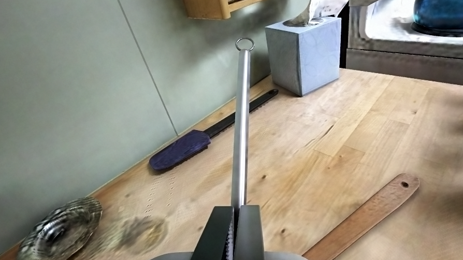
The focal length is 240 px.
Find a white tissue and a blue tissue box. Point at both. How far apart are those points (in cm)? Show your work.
White tissue: pixel (322, 3), depth ≈ 48.1 cm
Blue tissue box: pixel (299, 71), depth ≈ 47.3 cm
Difference across the image ≈ 14.8 cm
Depth difference = 48.1 - 47.3 = 0.8 cm
Total distance = √(difference across the image² + depth difference²) = √(14.8² + 0.8²) = 14.8 cm
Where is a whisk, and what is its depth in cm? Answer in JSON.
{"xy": [235, 200], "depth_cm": 8.8}
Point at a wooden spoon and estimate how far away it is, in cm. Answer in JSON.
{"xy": [410, 184], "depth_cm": 28.1}
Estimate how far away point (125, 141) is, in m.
0.397
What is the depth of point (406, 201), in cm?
27.3
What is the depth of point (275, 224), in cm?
27.7
